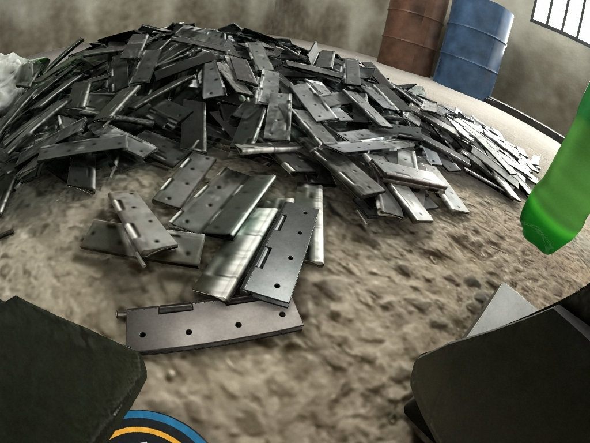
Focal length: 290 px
Q: What's the depth of the loose hinge at <219, 282> in this frame, in centimetres?
A: 20.9
Q: Report fingertip-to-grey steel hinge at <280, 283> range. [centimetres]
A: 13.4
Q: What lateral and vertical jog brings the TCP onto the line toward the spot at <390, 190>, in centimetres?
A: right: 11.8, up: 2.7
Q: What's the forward offset of the dark steel hinge at <157, 333> from the fingertips along the tool axis, in centimetres?
A: 8.4
